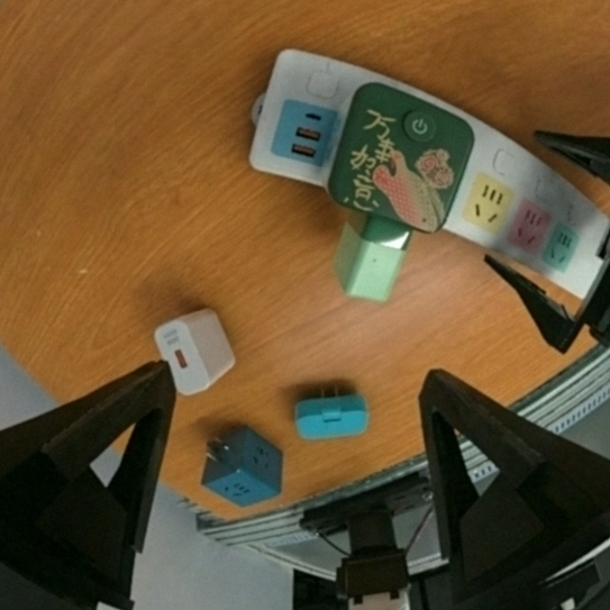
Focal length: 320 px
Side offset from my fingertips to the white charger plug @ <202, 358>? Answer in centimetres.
left 6.4 cm
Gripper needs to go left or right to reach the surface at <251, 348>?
left
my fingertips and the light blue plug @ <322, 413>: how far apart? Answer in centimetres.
17.5 cm
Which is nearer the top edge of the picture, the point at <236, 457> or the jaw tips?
the jaw tips
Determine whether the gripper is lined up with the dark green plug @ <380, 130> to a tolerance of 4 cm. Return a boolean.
false
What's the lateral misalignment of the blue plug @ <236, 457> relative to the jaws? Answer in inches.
left 2.3 in
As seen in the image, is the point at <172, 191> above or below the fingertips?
above
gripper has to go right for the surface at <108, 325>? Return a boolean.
false
